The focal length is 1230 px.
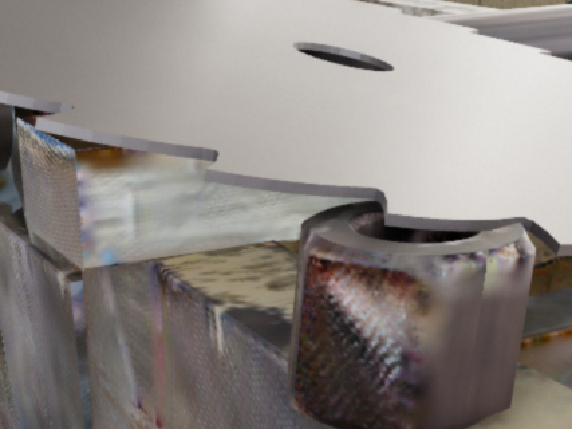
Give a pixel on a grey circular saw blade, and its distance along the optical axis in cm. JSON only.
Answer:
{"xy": [555, 168], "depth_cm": 27.7}

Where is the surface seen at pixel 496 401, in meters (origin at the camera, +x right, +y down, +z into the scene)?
(0.038, 0.034, 0.222)

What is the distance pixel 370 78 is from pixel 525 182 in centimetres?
8.7

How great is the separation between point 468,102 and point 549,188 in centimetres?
8.0

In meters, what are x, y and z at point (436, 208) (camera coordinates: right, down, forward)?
(0.027, -0.001, 0.221)

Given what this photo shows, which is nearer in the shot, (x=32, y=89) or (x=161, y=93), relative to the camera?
(x=32, y=89)

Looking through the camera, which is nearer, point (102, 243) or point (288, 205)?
point (102, 243)

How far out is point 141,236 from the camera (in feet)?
1.04

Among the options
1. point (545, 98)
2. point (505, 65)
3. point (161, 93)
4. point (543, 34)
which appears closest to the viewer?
point (161, 93)

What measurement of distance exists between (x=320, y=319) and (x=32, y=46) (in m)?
0.10

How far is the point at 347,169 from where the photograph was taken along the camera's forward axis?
233 millimetres

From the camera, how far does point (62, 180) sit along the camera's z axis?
12.42 inches

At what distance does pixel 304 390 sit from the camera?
22.2cm

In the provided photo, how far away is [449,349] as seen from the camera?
21.1 cm

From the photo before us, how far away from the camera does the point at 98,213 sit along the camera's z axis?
0.31 m

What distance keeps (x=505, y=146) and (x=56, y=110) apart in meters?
0.11

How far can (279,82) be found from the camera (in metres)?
0.30

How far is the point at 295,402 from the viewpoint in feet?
0.74

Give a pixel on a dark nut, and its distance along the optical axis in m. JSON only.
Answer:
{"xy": [387, 333], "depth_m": 0.211}
